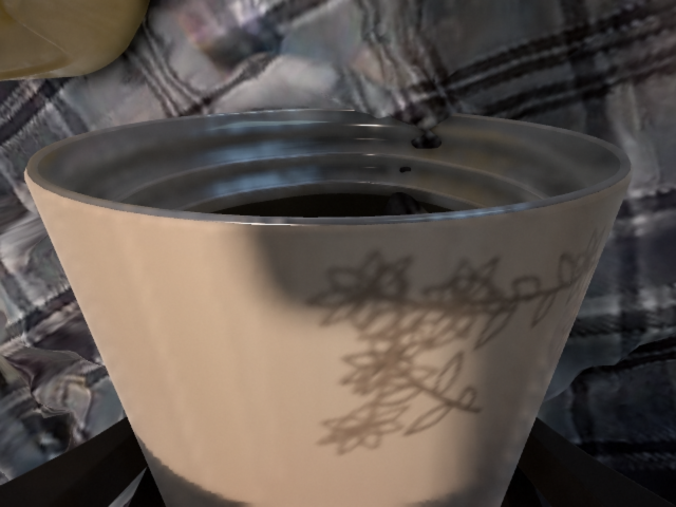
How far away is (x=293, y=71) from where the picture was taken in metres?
0.10

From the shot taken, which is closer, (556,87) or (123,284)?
(123,284)

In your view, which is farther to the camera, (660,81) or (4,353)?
(4,353)

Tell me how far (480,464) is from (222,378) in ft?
0.12

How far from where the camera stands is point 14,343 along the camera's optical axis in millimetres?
149

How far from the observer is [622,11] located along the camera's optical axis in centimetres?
8.8

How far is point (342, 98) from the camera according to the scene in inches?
4.13

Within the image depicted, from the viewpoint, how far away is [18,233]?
14.0 centimetres

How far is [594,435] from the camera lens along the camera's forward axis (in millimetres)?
131

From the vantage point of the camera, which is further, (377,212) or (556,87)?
(377,212)

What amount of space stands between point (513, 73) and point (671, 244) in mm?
55

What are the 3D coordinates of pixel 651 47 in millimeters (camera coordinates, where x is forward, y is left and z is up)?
(89, -68, 45)

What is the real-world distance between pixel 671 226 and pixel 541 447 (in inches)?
2.46

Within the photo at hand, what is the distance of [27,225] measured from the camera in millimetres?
144

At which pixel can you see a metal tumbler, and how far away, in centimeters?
[308, 377], 3.9 centimeters

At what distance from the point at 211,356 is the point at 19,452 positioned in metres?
0.18

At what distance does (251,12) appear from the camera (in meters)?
0.10

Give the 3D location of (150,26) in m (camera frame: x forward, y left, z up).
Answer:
(0.111, 0.051, 0.061)
